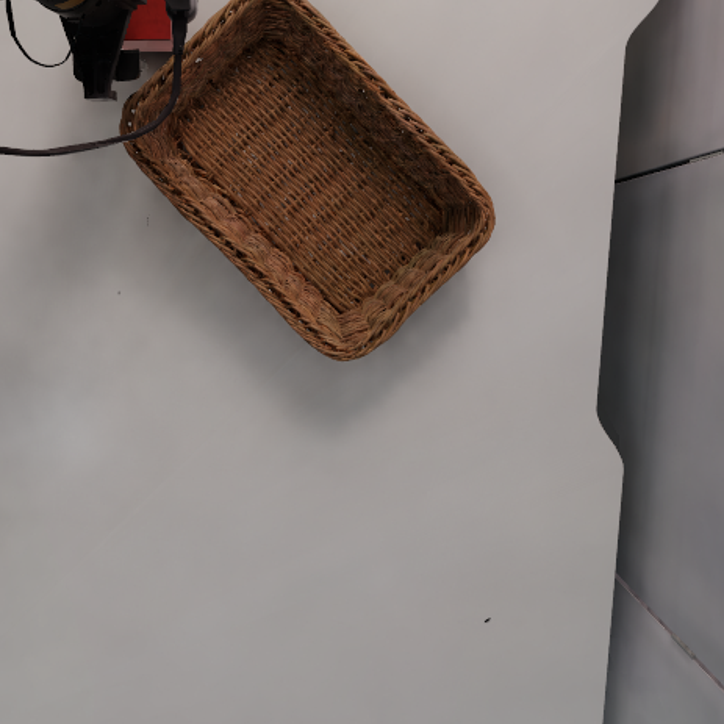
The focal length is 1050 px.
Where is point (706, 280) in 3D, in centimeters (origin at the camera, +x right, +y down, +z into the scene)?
(28.3, -6.7, 88.0)

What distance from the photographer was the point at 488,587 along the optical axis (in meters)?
1.00

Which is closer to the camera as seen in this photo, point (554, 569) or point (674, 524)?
point (674, 524)

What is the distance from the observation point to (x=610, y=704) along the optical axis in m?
1.08

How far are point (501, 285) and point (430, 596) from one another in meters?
0.30

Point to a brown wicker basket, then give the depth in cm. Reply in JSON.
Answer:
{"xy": [208, 208], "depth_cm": 90.3}

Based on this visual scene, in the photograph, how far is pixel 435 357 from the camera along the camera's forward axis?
0.97 meters

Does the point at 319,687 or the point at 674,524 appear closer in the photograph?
the point at 674,524

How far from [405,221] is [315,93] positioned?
14.1 centimetres

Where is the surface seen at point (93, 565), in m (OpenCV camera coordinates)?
(-0.250, 0.189, 0.979)

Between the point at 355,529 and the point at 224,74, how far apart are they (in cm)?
43.2

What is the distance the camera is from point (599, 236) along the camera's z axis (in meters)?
0.97

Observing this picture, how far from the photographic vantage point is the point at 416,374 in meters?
0.98

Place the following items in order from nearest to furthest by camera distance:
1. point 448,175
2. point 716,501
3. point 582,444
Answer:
point 716,501 < point 448,175 < point 582,444

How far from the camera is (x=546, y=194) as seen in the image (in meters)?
0.97

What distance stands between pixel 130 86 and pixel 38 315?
225 mm

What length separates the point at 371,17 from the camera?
0.94 m

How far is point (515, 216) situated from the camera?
3.171 ft
